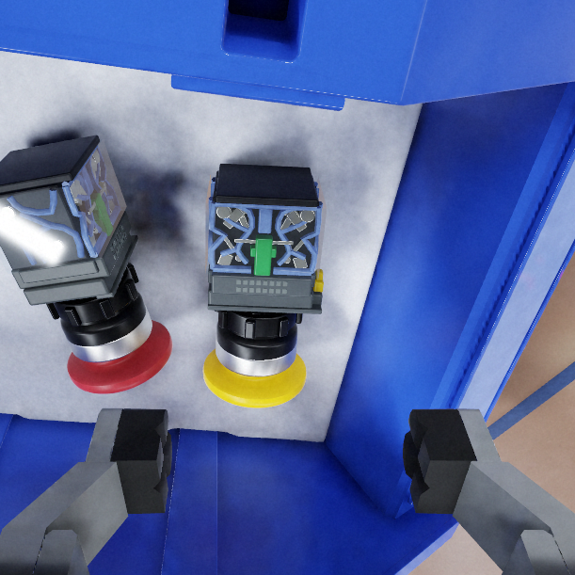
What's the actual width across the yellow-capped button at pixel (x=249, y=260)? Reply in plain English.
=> The estimated width of the yellow-capped button at pixel (x=249, y=260) is 38 millimeters.
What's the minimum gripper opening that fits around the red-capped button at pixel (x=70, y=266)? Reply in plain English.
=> Side to side, the width of the red-capped button at pixel (x=70, y=266) is about 40 millimeters.
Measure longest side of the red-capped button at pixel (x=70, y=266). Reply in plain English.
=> The object referred to as the red-capped button at pixel (x=70, y=266) is roughly 82 millimeters long.
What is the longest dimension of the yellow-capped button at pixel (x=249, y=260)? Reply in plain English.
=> Measured along its longest side, the yellow-capped button at pixel (x=249, y=260) is about 82 millimeters.
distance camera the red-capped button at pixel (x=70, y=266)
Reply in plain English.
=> Measured from the camera, the red-capped button at pixel (x=70, y=266) is 181 millimeters away.
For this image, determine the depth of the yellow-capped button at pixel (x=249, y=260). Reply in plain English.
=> The depth of the yellow-capped button at pixel (x=249, y=260) is 188 millimeters.
